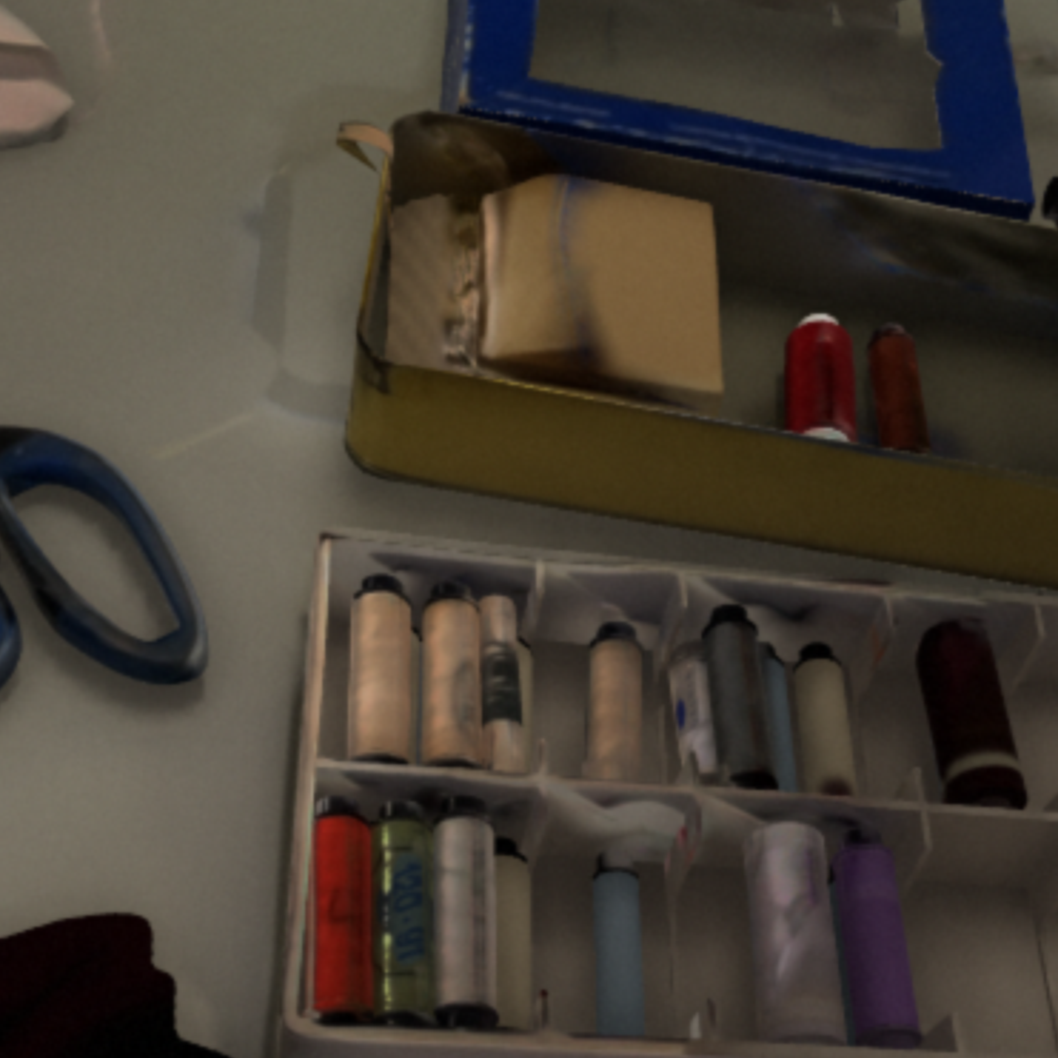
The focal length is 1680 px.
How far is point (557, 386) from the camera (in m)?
0.48
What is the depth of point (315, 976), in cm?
36.3
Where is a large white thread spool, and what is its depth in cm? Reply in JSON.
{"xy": [791, 848], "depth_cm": 39.9}
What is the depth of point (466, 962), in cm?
36.8
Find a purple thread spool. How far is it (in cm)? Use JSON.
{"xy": [874, 971], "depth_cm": 38.7}
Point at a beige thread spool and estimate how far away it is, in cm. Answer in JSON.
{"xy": [605, 745], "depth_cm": 41.9}
